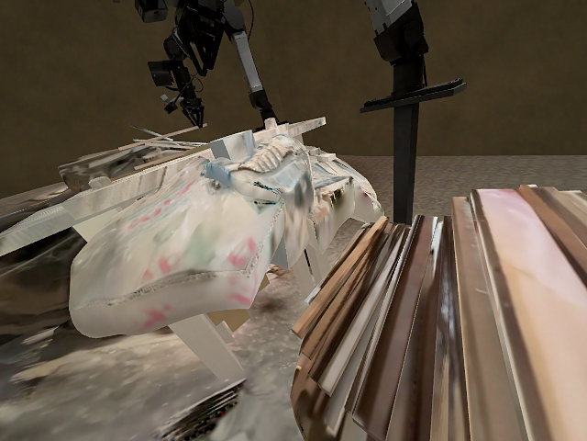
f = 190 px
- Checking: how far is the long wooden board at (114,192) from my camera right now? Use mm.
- 291 mm
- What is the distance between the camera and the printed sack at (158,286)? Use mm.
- 213 mm
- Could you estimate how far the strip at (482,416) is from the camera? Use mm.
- 115 mm
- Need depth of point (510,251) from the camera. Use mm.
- 181 mm
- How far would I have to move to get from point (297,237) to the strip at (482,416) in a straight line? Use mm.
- 246 mm
